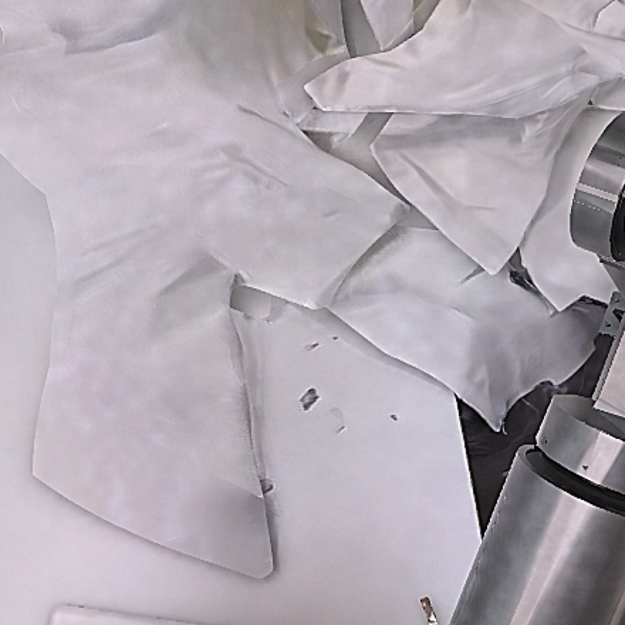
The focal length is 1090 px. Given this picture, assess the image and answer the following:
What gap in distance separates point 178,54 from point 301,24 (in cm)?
9.2

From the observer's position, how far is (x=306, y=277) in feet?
2.892

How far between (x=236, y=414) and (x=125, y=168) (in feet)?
0.739

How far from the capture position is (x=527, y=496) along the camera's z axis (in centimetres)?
42.7

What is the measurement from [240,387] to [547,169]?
0.305 metres

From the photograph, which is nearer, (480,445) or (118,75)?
(118,75)

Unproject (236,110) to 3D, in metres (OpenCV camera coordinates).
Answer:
(-0.056, -0.149, 0.806)

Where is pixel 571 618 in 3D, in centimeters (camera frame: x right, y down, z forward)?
(9.9, 11.7, 41.8)

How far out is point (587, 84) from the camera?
801mm

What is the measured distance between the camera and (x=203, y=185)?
0.830 m

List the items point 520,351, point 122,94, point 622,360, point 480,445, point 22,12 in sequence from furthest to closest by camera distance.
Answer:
1. point 480,445
2. point 520,351
3. point 122,94
4. point 22,12
5. point 622,360

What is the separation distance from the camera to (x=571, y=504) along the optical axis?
1.356 ft

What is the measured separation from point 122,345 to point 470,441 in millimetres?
687

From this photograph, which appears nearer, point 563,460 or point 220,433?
point 563,460

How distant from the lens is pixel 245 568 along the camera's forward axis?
898mm

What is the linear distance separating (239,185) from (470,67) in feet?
0.632

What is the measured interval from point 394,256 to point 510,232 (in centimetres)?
9.8

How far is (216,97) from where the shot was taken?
80.2cm

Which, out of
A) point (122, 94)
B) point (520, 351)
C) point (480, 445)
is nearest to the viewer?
point (122, 94)

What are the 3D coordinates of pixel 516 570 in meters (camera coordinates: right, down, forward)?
(0.080, 0.101, 0.426)

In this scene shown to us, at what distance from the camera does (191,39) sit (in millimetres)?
772

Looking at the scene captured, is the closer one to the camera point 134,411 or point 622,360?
point 622,360

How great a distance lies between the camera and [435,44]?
779 millimetres
